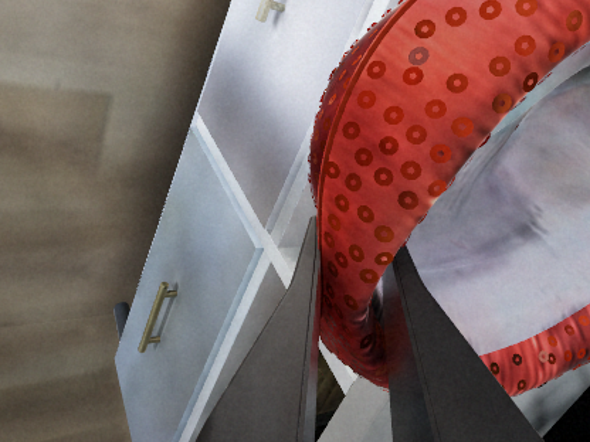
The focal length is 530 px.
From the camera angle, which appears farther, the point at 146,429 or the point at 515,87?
the point at 146,429

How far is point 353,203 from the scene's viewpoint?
13.1 cm

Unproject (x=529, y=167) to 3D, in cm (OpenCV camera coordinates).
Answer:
(12.2, -2.8, 26.6)

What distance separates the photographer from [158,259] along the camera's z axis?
2.821 feet

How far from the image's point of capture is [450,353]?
12.1cm

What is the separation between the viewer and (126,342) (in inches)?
38.46

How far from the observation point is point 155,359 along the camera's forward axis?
0.855 meters

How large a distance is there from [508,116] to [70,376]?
1.183 m

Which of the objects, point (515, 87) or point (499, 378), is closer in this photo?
point (515, 87)

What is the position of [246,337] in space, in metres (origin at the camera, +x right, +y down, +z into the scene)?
(-0.058, 0.136, 0.664)

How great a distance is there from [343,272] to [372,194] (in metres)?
0.024

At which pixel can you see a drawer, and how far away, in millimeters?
(165, 323), 825 millimeters

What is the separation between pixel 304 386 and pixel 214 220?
0.583 metres

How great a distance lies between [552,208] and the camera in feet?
0.853

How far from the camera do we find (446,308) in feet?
0.704

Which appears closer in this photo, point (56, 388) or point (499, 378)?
point (499, 378)

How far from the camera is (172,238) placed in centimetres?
81.2

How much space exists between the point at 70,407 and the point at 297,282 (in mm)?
1307
